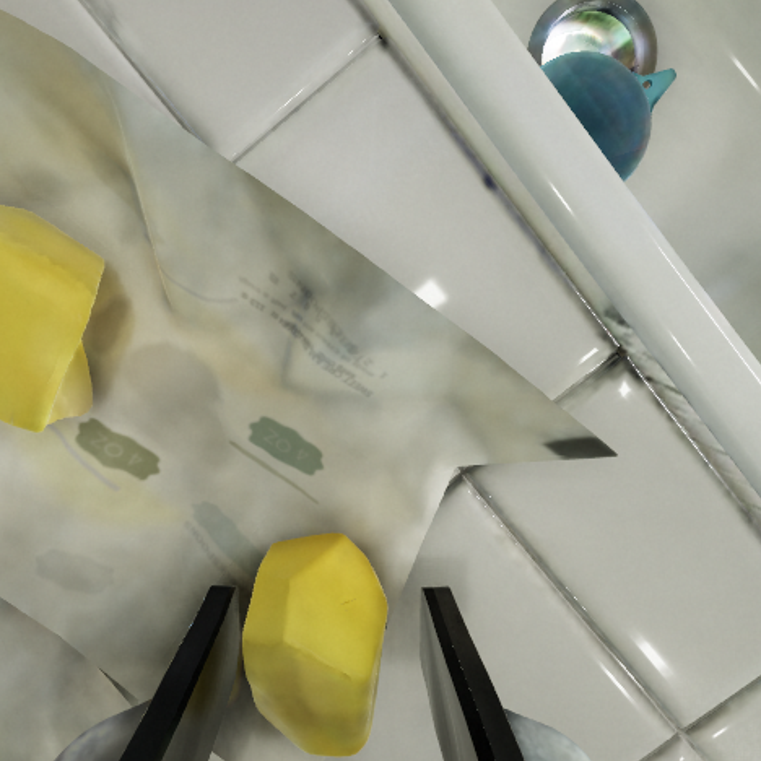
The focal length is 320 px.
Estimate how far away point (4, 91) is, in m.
0.063
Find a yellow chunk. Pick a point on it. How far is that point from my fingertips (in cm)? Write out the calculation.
Where the fingertips would meet: pixel (330, 609), depth: about 8.4 cm
Yellow chunk: pixel (329, 625), depth: about 6.6 cm
Forward = object depth - fingertip depth = 6.6 - 8.4 = -1.8 cm
Right of the fingertips: about 0.1 cm
Down from the fingertips: about -1.3 cm
Distance = sqrt(forward^2 + right^2 + down^2) = sqrt((-1.8)^2 + 0.1^2 + (-1.3)^2) = 2.2 cm
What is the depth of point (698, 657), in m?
0.098
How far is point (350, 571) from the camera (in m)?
0.080
